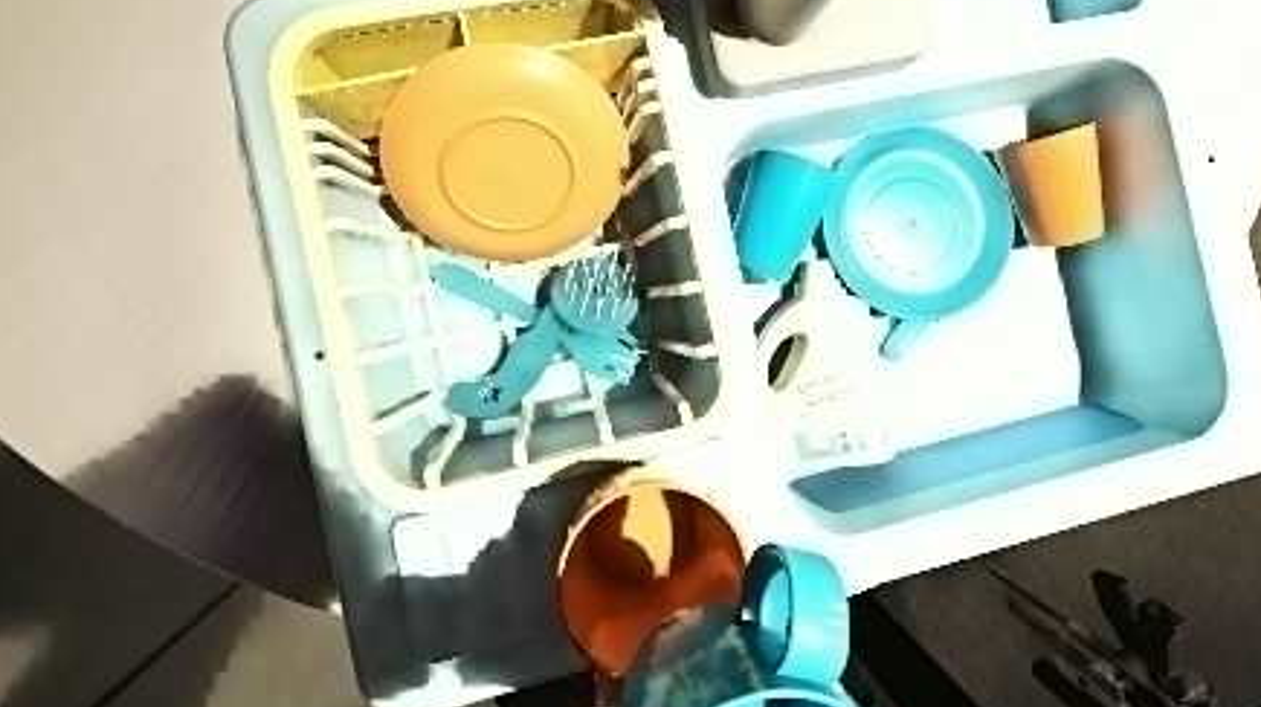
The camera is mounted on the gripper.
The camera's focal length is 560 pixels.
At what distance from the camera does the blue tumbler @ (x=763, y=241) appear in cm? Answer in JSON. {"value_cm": 24.8}
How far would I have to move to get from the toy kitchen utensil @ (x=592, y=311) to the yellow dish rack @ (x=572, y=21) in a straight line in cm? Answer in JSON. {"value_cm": 12.0}
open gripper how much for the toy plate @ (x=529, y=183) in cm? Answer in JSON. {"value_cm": 9.6}
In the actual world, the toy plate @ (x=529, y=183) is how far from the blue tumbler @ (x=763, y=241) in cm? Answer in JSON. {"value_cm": 10.4}
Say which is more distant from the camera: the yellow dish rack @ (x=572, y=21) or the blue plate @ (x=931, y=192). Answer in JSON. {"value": "blue plate"}
